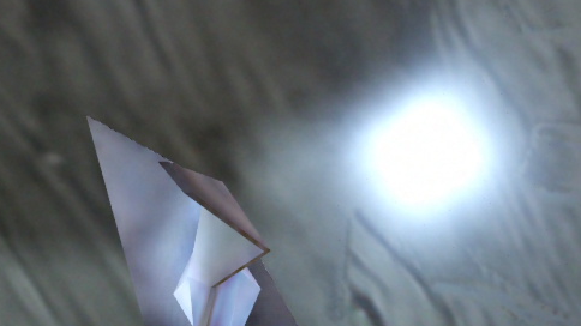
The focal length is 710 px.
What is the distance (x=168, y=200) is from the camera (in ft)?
0.326

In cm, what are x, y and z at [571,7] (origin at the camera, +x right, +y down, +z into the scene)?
(6.7, -3.7, 17.4)

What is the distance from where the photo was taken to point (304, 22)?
0.565ft

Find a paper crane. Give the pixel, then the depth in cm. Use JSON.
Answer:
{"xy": [190, 231], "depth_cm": 10.0}

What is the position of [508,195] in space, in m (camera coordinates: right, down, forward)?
(0.055, 0.008, 0.184)

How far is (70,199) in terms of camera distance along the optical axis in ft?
0.588

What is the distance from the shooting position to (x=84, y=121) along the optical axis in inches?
6.89

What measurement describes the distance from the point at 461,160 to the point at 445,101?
0.016 meters

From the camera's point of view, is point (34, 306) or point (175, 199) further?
point (34, 306)

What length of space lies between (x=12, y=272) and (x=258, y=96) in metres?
0.081

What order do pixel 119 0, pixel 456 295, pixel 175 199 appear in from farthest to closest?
pixel 456 295
pixel 119 0
pixel 175 199

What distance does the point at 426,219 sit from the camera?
7.27 inches

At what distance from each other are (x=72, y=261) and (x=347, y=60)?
8.9 cm

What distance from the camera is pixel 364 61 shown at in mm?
175

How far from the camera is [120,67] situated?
0.173m

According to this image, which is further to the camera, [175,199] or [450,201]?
[450,201]

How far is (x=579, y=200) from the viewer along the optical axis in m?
0.185
